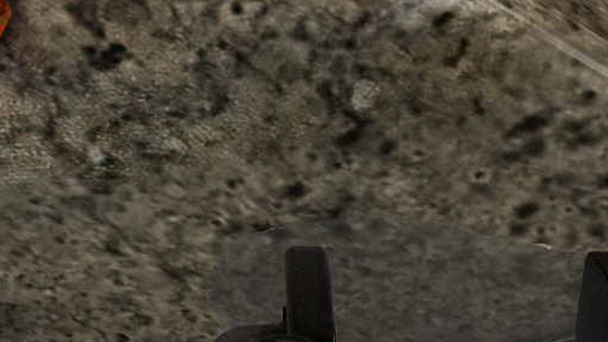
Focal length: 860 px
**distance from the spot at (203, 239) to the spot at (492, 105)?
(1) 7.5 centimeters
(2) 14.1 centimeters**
2

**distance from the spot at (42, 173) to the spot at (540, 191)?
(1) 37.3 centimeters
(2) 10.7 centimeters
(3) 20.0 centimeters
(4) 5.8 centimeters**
3

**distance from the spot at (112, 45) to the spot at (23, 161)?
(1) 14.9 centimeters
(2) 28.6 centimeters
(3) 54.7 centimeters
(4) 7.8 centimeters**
4

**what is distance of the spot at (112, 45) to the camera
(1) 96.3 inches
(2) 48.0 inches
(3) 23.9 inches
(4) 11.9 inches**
4

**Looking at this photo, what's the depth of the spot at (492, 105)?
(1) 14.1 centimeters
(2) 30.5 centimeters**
2

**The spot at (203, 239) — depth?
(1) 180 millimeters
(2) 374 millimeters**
2

